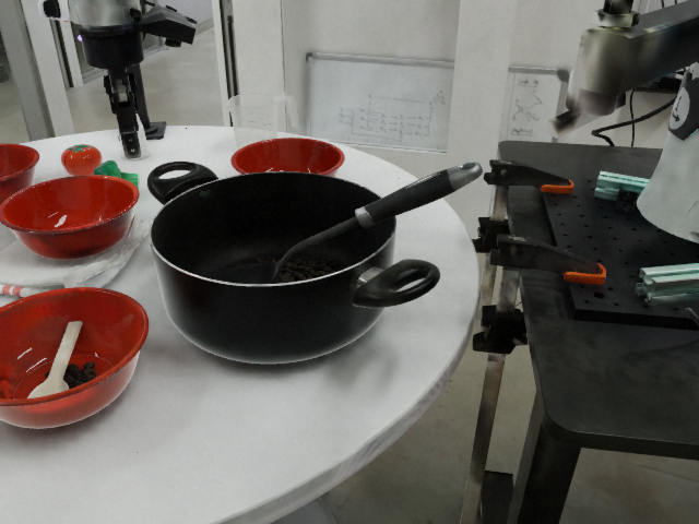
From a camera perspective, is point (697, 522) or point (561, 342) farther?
point (697, 522)

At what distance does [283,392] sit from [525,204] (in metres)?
0.385

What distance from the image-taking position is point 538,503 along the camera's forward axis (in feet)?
2.850

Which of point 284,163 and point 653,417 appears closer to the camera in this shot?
point 653,417

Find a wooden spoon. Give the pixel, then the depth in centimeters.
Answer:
(67,345), 58.4 centimeters

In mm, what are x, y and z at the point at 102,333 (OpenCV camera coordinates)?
(-240, 69, 615)

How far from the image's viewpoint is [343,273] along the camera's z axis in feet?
1.814

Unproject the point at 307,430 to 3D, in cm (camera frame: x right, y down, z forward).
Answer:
(-3.5, 14.2, 53.4)

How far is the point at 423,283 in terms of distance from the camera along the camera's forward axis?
0.522m

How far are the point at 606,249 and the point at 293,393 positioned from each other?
35.1 centimetres

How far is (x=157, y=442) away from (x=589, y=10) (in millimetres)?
1943

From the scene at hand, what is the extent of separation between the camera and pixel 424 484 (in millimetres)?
1378

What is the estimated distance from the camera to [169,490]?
1.580 ft

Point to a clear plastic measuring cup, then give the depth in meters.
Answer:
(250, 111), 1.017 meters

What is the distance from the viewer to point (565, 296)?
0.600 meters

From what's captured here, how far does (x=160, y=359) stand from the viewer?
2.010 ft

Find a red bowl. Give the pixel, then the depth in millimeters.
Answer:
[61, 225], 829 millimeters

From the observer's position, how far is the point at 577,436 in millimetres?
454

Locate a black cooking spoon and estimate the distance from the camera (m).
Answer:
(454, 181), 0.611 m

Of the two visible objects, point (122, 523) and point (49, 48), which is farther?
point (49, 48)

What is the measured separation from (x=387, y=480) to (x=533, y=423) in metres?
0.622
